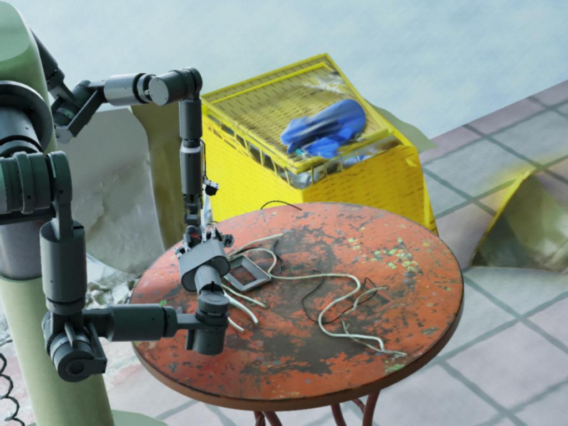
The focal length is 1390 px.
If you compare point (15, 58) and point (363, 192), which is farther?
point (363, 192)

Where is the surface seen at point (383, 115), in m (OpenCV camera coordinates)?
(0.279, -0.274, 3.923)

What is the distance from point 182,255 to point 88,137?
140.5 cm

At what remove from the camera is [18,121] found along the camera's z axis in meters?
2.285

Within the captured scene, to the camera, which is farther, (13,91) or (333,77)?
(333,77)

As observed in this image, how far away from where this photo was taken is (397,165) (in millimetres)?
3698

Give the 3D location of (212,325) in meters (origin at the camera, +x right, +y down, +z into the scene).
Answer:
(-0.129, 0.201, 2.499)

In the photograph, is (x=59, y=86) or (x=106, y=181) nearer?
(x=59, y=86)

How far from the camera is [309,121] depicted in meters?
3.657

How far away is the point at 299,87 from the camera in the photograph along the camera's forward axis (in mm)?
4051

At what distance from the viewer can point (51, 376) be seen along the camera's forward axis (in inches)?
108.86

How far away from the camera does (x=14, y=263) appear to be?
8.647 ft

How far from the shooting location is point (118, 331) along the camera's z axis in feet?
7.969

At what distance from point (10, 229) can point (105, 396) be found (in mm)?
472

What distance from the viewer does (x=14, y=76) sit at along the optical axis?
2.351m

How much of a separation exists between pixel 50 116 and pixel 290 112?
1.573m

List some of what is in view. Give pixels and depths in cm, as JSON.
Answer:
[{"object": "long cream cord", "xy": [274, 264], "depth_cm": 300.0}, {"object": "blue cloth", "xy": [349, 120], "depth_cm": 365.4}, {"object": "dark grey switch faceplate", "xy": [233, 262], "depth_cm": 302.0}, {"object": "broken mortar", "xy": [118, 293], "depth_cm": 424.1}]

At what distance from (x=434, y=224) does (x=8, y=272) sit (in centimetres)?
154.7
